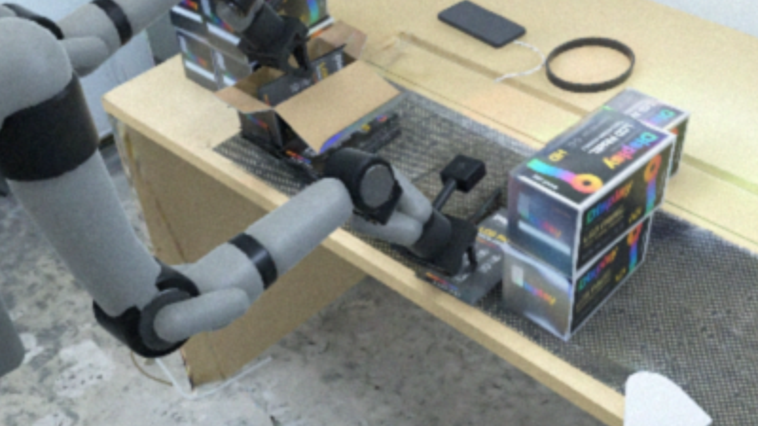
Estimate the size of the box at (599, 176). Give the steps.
Actual span ≈ 21.6 cm
Edges: (513, 247), (659, 128)
Apparent span = sqrt((659 - 513)^2 + (247 - 128)^2) = 188 px
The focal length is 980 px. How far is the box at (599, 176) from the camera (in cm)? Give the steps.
Depth = focal length * actual span / apparent span = 980 * 21.6 / 188 = 112.6 cm
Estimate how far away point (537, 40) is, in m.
1.681
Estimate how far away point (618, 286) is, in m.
1.257
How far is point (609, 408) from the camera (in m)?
1.130
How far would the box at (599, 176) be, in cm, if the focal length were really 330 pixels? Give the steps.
Depth = focal length * actual span / apparent span = 330 * 21.6 / 188 = 37.9 cm
